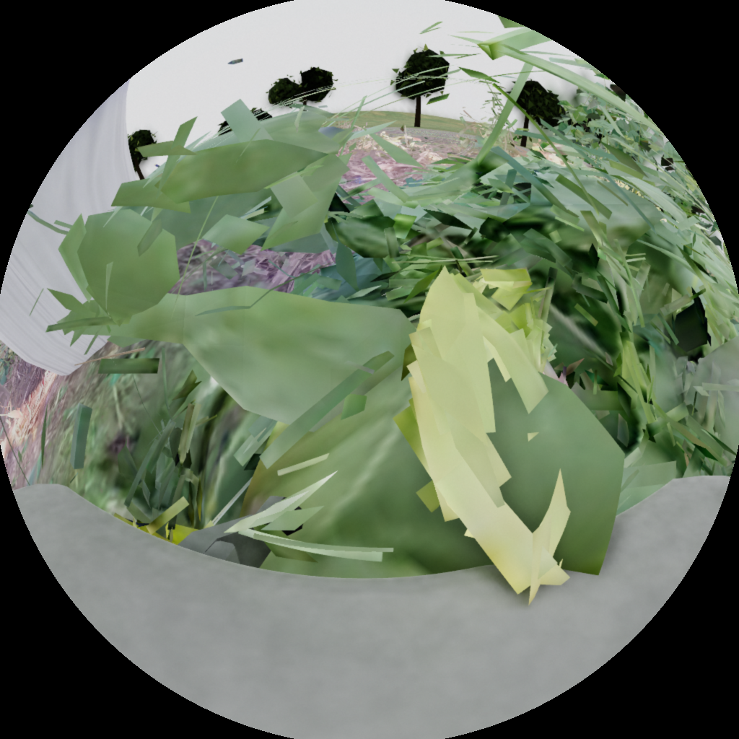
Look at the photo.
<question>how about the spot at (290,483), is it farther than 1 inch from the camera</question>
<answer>yes</answer>
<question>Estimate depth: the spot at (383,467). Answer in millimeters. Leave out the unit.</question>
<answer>68</answer>
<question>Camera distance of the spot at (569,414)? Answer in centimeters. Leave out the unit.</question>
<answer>4.3</answer>
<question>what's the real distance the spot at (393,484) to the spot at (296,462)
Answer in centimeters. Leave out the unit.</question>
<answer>4.5</answer>
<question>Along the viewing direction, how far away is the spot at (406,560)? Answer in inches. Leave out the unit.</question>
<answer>1.6</answer>
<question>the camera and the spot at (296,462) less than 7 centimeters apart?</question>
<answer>no</answer>
